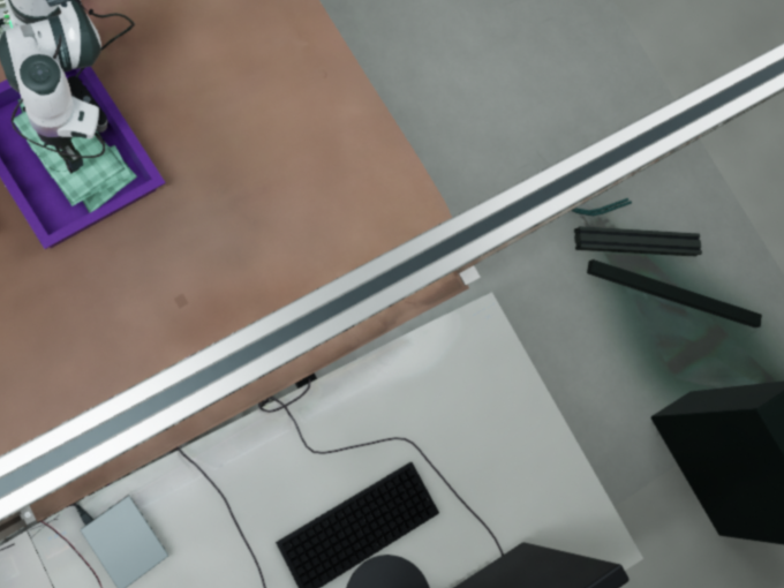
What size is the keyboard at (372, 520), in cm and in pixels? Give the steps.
Real size ≈ 35.9 cm
Edge pixels: (289, 570), (426, 488)
Size in pixels = sqrt((426 - 289)^2 + (570 - 488)^2) = 160 px
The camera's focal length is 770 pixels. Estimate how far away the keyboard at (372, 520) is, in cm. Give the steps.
Distance from the camera = focal length * real size / size in pixels = 770 * 35.9 / 160 = 172.8 cm
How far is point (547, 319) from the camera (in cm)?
272.6
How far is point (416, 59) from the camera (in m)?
2.872
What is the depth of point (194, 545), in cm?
164.9
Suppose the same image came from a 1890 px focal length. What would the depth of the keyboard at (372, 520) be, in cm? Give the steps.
Distance from the camera = focal length * real size / size in pixels = 1890 * 35.9 / 160 = 424.1 cm
